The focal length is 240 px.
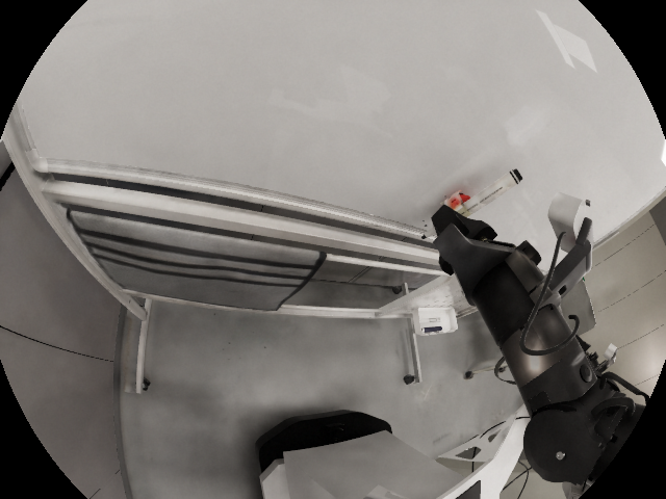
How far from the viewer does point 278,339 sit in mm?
911

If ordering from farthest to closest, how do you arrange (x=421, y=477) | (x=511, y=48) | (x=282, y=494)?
1. (x=282, y=494)
2. (x=421, y=477)
3. (x=511, y=48)

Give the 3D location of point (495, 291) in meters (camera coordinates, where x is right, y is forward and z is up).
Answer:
(0.122, 0.150, -0.031)

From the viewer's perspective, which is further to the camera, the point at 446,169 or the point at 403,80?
the point at 446,169

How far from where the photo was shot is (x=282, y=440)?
1.964ft

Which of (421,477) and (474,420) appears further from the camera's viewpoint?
(474,420)

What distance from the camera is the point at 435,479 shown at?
0.34 metres

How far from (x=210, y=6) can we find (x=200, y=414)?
1.00 m

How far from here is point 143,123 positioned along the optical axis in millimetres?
129

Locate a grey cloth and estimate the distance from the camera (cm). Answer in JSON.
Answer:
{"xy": [172, 253], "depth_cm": 28.6}

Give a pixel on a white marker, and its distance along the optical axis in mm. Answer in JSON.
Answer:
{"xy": [504, 182], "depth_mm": 189}

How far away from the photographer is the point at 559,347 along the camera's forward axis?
0.08 m

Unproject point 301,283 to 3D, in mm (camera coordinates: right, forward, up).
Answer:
(-54, 406, -58)

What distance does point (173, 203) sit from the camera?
0.22 m

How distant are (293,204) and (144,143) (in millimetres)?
156

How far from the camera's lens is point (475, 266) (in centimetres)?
15.4

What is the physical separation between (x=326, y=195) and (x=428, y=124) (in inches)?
4.64

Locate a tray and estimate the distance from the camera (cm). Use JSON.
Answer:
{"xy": [450, 313], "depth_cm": 78.4}

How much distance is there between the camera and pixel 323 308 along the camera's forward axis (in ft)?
1.96

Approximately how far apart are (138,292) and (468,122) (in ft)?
2.19
